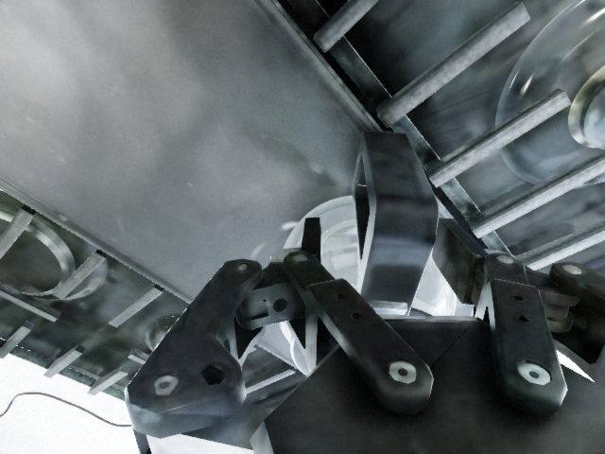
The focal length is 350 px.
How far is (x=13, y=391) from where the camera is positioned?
1.718 ft

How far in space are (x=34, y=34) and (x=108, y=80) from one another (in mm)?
41

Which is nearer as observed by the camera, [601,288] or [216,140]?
[601,288]

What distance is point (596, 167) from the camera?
222mm

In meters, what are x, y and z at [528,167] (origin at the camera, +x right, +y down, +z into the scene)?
(0.176, -0.046, 0.271)

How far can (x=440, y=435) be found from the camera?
64mm

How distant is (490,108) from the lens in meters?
0.252

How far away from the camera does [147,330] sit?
0.444 meters

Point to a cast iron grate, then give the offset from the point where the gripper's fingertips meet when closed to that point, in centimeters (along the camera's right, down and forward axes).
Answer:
(395, 119), offset (2.0, -6.7, 4.0)

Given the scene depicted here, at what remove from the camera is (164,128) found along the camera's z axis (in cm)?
22.3

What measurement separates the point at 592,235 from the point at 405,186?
0.200 m

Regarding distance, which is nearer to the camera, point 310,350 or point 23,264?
point 310,350

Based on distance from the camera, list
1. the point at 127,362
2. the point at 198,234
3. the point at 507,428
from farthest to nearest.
1. the point at 127,362
2. the point at 198,234
3. the point at 507,428

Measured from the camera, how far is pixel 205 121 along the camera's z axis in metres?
0.219

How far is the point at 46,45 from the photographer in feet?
0.641

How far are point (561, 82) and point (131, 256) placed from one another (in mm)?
343

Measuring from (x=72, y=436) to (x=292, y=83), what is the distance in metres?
0.751

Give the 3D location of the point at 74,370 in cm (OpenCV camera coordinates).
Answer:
(-29.5, 18.5, 45.0)
